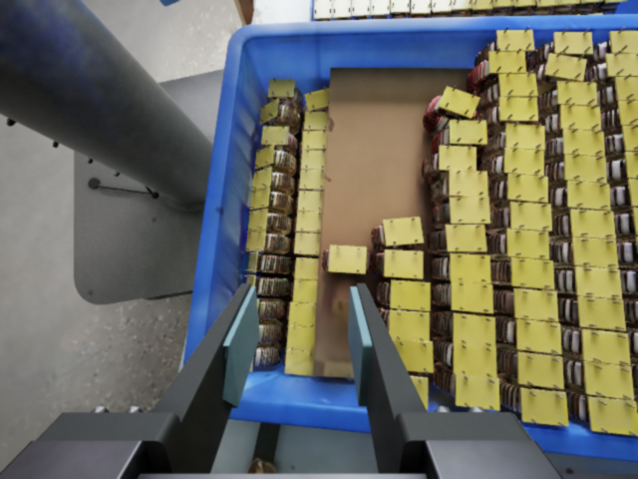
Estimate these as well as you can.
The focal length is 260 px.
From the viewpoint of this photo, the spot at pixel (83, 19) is 27 cm away.
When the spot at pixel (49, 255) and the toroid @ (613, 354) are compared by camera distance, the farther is the spot at pixel (49, 255).
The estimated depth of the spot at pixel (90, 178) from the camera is 63 cm.
